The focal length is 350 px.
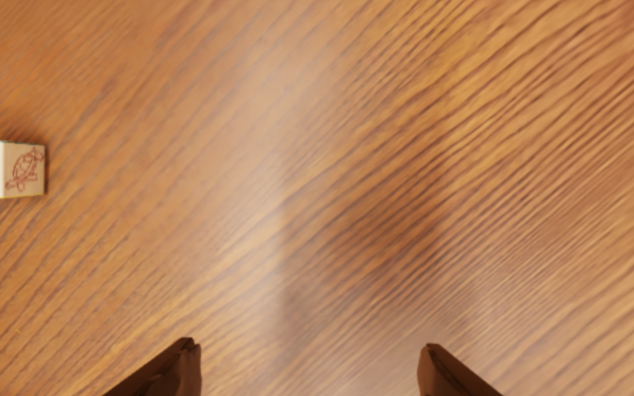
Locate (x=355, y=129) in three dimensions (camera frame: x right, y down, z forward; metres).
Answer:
(0.023, -0.040, 0.208)

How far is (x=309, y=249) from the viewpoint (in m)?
0.215

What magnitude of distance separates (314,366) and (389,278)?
0.074 metres

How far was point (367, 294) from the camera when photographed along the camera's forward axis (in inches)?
8.51

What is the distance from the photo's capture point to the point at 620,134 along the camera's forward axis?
7.97 inches

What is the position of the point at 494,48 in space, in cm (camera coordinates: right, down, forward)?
(10.1, -8.5, 20.1)

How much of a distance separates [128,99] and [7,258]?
0.127 meters

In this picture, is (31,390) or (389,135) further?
(31,390)

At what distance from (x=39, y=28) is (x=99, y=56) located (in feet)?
0.126

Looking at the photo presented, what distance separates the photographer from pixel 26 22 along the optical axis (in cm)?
20.9

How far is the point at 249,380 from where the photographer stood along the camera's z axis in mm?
224

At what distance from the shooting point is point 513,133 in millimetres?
205

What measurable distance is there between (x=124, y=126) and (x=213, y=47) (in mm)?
71

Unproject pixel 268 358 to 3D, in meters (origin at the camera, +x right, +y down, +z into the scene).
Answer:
(-0.030, 0.101, 0.222)

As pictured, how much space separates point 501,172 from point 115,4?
24.5 centimetres

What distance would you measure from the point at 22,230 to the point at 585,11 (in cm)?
35.6

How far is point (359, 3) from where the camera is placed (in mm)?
201

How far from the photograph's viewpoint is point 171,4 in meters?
0.205

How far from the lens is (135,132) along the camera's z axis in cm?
21.2

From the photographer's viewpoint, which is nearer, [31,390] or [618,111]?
[618,111]
